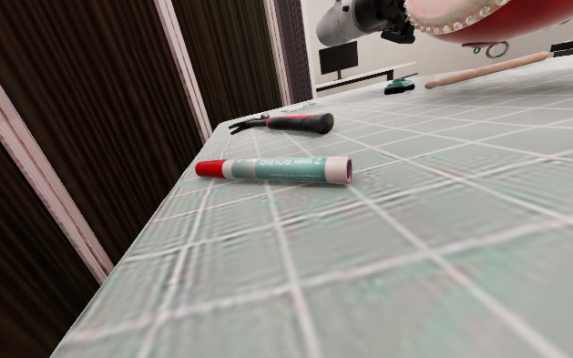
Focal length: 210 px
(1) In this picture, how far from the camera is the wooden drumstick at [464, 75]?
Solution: Close to 43.1 centimeters.
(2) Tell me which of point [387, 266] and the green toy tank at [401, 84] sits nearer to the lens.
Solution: Point [387, 266] is closer.
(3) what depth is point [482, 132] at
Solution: It's 17.3 centimeters away.
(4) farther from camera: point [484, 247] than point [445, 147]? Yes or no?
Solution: no
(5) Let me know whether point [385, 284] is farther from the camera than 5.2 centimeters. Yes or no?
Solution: yes
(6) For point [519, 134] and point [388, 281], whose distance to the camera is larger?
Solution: I'd go with point [519, 134].
